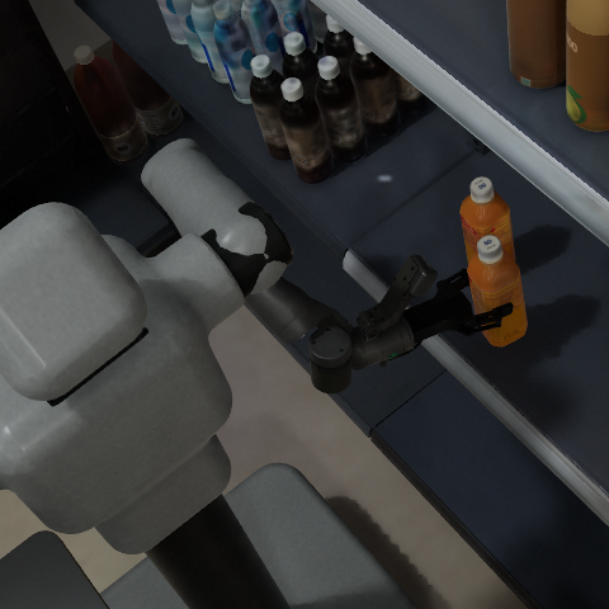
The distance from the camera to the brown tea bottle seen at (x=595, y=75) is 1.21 metres.
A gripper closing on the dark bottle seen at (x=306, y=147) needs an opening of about 0.06 metres.
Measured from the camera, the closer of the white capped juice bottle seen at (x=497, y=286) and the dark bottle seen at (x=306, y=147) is the white capped juice bottle.
